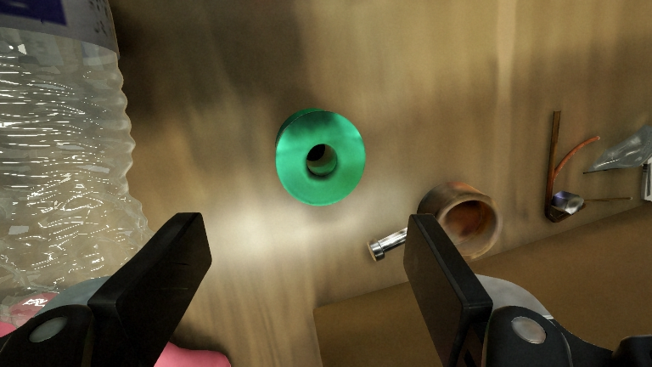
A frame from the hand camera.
<question>Find the real distance, not the image one, between the green tape spool near [333, 132] and the crumpled plastic packaging near [626, 150]. (in cm)</question>
<answer>From the green tape spool near [333, 132] to the crumpled plastic packaging near [626, 150] it is 24.0 cm.</answer>
<question>Is the crumpled plastic packaging near [626, 150] less than 34 cm away from where the picture was taken?</question>
<answer>Yes.</answer>
<question>At what distance from the camera does the metal bolt near [377, 252] appear? (in cm)</question>
<answer>The metal bolt near [377, 252] appears at a camera distance of 19.4 cm.</answer>
<question>Along the optical axis, what's the offset from the green tape spool near [333, 132] to the point at [275, 139]? (in cm)</question>
<answer>The extra depth of the point at [275, 139] over the green tape spool near [333, 132] is 3.1 cm.</answer>
<question>Please compute the straight-line distance between the point at [419, 204] and the metal bolt near [377, 252]. (in cm)</question>
<answer>A straight line from the point at [419, 204] to the metal bolt near [377, 252] would be 4.7 cm long.</answer>
<question>Judging from the image, how far is the point at [278, 337] from the point at [609, 45]? (in cm)</question>
<answer>distance from the point at [278, 337] to the point at [609, 45] is roughly 32.3 cm</answer>
<question>What's the 3D distance the point at [415, 141] to the point at [463, 185]? (in cm)</question>
<answer>The distance separating the point at [415, 141] and the point at [463, 185] is roughly 4.7 cm.</answer>
